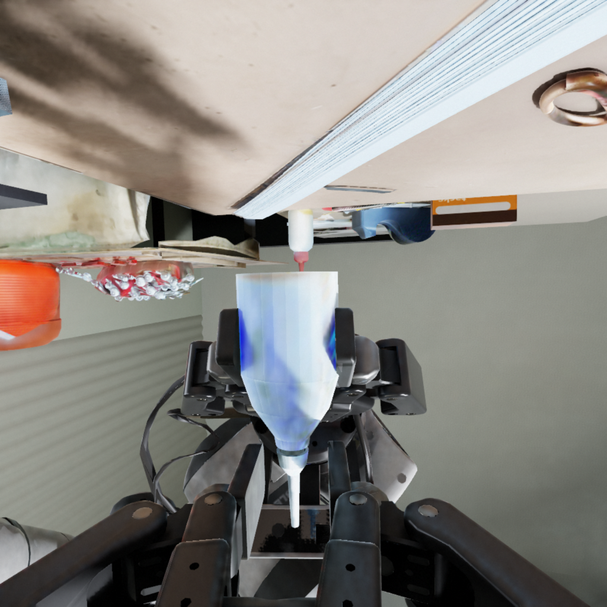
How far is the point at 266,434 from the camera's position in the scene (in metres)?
0.24

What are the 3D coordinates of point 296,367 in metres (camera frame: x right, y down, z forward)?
(-0.003, 0.022, 0.132)

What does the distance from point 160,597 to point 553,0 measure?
0.22 m

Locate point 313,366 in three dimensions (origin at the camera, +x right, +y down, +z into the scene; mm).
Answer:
(4, 22, 134)

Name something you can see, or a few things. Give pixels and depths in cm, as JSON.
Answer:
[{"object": "scissors", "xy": [588, 85], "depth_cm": 19.9}, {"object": "glue bottle", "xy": [306, 236], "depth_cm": 79.1}]

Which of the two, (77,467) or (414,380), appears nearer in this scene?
(414,380)

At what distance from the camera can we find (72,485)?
159.7 centimetres

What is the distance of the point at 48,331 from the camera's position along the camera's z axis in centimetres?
113.1

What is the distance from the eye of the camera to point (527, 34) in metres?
0.17

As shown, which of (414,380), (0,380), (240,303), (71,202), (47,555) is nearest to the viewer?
(47,555)

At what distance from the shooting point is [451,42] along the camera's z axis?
0.570 ft

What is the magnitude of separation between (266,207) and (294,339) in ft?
1.23

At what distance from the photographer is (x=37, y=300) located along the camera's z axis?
1095mm

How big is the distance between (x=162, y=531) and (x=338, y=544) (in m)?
0.05

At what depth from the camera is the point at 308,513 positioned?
243mm

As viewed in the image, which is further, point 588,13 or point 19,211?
point 19,211

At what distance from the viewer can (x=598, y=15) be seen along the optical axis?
153mm

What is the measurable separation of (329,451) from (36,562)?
0.291 ft
